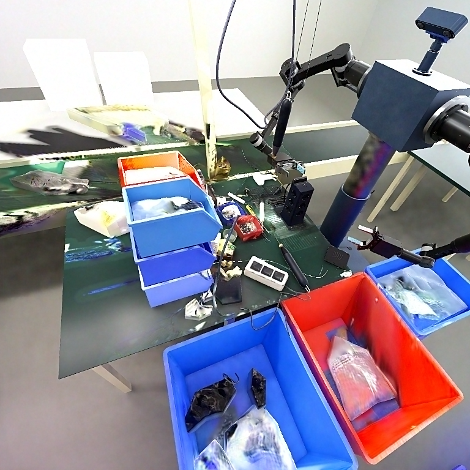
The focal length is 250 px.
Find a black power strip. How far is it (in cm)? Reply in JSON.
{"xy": [301, 197], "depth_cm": 114.6}
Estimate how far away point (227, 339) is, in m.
1.04
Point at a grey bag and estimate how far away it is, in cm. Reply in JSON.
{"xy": [41, 181], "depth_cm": 128.2}
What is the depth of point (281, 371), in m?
1.08
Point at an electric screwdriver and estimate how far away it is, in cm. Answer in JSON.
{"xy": [279, 125], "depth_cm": 91.1}
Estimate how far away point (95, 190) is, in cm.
135.5
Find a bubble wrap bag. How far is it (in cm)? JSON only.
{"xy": [362, 388], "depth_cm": 112.8}
